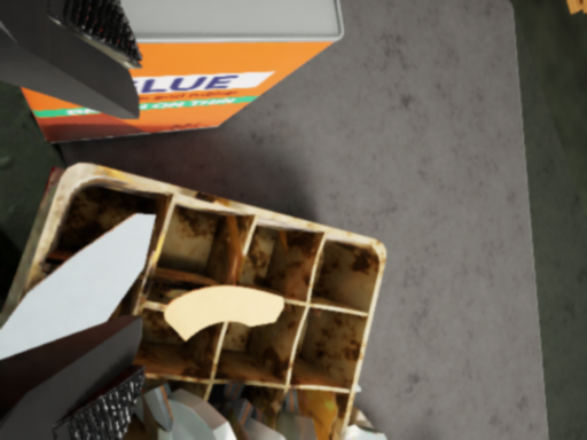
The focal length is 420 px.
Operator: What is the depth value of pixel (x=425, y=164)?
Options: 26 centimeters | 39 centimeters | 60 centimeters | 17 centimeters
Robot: 60 centimeters
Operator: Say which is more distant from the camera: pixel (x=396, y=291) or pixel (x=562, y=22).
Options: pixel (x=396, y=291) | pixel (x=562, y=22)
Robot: pixel (x=562, y=22)
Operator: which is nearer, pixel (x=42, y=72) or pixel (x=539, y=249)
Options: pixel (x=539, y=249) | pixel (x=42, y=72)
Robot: pixel (x=42, y=72)
